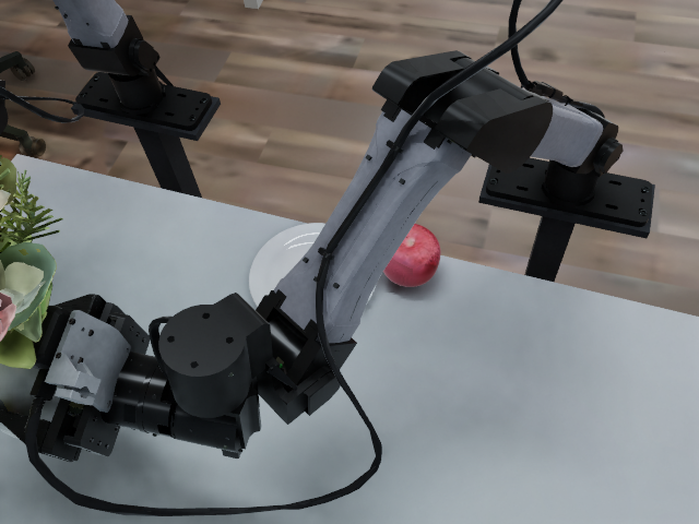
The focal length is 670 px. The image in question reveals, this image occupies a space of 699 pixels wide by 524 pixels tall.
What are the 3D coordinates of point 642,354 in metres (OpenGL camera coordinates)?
(0.324, -0.102, -0.738)

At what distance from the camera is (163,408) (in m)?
0.492

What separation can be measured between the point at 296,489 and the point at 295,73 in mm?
1686

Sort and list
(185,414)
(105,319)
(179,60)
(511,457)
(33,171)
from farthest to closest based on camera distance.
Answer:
(179,60) → (33,171) → (511,457) → (105,319) → (185,414)

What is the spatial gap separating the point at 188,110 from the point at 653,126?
145.6cm

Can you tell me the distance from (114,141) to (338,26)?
0.832 meters

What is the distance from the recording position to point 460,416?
711 mm

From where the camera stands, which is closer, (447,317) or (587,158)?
(587,158)

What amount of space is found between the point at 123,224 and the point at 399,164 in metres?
0.526

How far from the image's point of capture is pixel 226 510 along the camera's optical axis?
53.0 cm

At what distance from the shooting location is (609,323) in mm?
761

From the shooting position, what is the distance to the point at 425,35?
2.199 m

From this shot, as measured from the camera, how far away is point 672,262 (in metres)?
1.651

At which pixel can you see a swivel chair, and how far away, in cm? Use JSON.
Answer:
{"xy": [12, 133], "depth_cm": 193.1}

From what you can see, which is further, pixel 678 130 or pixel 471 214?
pixel 678 130

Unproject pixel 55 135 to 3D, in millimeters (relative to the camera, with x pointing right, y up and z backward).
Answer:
(-908, 389, -2061)

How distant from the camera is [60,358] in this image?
0.439 m

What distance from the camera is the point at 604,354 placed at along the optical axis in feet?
2.430
